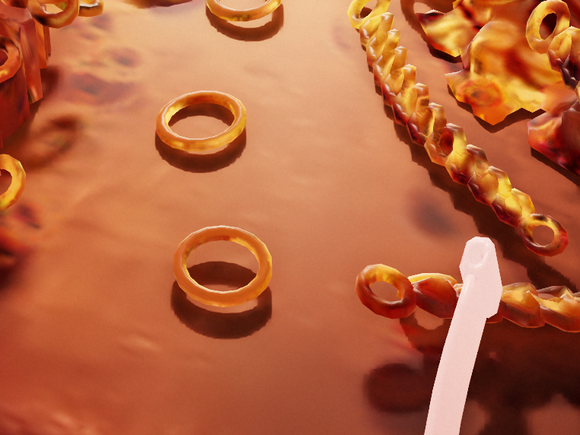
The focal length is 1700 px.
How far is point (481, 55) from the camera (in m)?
0.565
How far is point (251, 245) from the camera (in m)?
0.499
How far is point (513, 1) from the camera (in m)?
0.584
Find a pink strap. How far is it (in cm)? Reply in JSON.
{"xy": [478, 256], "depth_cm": 47.2}
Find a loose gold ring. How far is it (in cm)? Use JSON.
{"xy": [213, 296], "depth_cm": 48.6}
